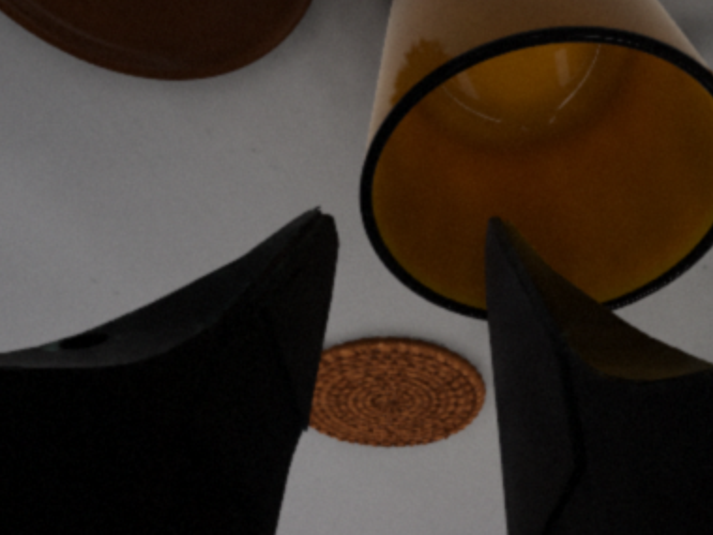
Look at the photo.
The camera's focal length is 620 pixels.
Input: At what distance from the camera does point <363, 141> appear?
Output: 24 cm
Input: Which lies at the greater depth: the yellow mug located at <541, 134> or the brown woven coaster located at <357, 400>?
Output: the brown woven coaster
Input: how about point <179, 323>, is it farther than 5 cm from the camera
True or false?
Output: true
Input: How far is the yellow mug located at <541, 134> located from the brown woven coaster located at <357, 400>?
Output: 20 cm
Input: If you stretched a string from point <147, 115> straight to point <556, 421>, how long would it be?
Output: 20 cm
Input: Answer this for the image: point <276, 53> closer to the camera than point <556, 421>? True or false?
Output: false
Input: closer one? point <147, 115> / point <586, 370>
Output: point <586, 370>
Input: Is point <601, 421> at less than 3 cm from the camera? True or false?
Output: false
